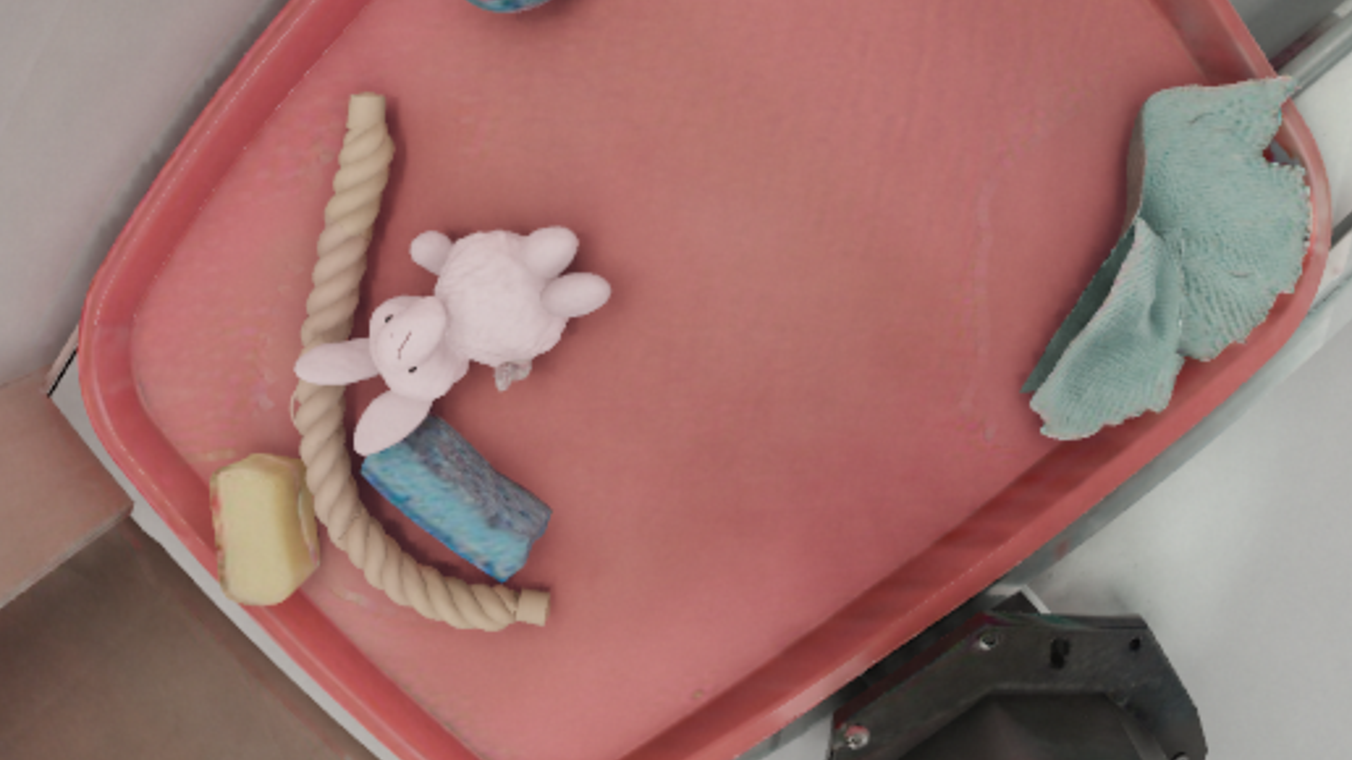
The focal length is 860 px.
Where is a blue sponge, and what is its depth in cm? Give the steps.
Location: (415, 470)
Opposite edges: (395, 443), (528, 552)
Apparent span = √((528 - 395)² + (552 - 443)²) = 172 px
Physical span ≈ 5.8 cm
Depth = focal length × physical span / apparent span = 860 × 5.8 / 172 = 29.0 cm
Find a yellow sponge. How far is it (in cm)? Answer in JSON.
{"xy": [273, 551], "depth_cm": 28.5}
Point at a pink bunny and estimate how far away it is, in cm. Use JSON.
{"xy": [417, 339], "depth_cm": 24.0}
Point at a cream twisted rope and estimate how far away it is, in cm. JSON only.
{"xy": [328, 418], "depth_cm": 28.0}
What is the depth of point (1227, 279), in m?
0.246
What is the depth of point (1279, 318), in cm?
24.1
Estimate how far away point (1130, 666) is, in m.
0.272
